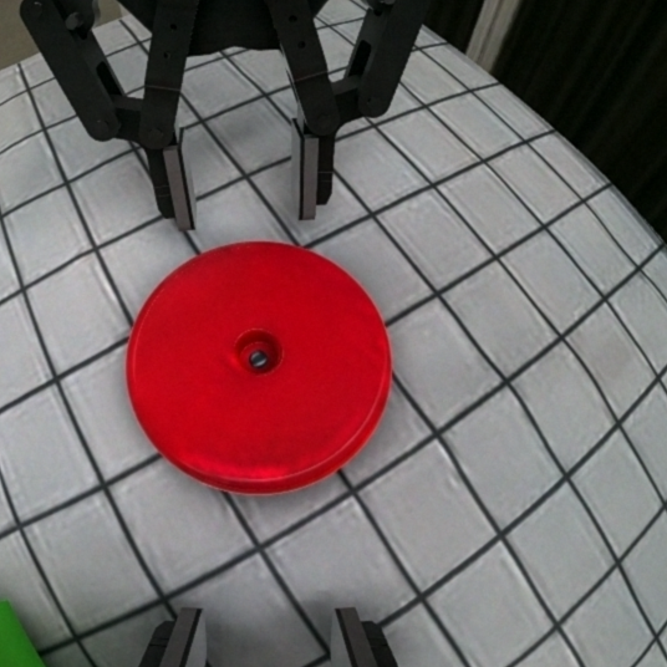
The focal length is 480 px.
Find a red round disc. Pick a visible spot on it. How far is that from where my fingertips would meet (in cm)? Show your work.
Where the fingertips would meet: at (268, 640), depth ≈ 13.0 cm
Red round disc: at (303, 398), depth ≈ 16.2 cm
Ahead = object depth - fingertip depth = 16.2 - 13.0 = 3.2 cm
Right of the fingertips ≈ 1.2 cm
Down from the fingertips ≈ -7.5 cm
Total distance = √(ahead² + right² + down²) = √(3.2² + 1.2² + (-7.5)²) = 8.2 cm
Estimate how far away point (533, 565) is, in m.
0.15
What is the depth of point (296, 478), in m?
0.15
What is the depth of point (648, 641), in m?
0.13
